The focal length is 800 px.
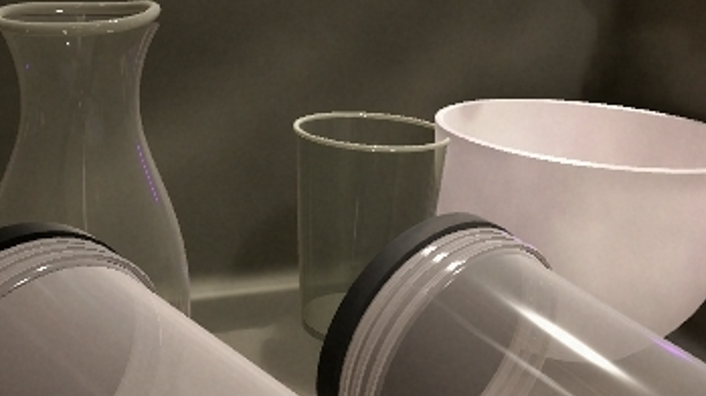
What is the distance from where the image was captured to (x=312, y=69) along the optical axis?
0.41 meters

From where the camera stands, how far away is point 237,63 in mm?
393

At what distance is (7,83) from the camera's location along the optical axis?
1.151ft

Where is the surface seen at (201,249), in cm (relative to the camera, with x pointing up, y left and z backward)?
(-2.7, 8.0, -41.4)

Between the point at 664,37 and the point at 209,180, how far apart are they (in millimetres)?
254

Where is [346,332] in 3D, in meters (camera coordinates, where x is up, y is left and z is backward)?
(-0.042, 0.002, -0.246)

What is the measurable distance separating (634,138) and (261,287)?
217 millimetres

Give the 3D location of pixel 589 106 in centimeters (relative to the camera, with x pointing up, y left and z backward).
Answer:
(5.0, -13.0, -44.6)

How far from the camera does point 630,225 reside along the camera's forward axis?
32.0cm

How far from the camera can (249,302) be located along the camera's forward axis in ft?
1.36

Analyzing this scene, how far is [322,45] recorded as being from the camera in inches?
16.10

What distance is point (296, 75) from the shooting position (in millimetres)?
408

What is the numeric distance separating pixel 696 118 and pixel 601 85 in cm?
7.1

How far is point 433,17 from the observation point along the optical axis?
0.43m

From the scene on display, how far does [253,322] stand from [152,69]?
0.435 feet

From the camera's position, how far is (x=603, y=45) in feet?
1.56
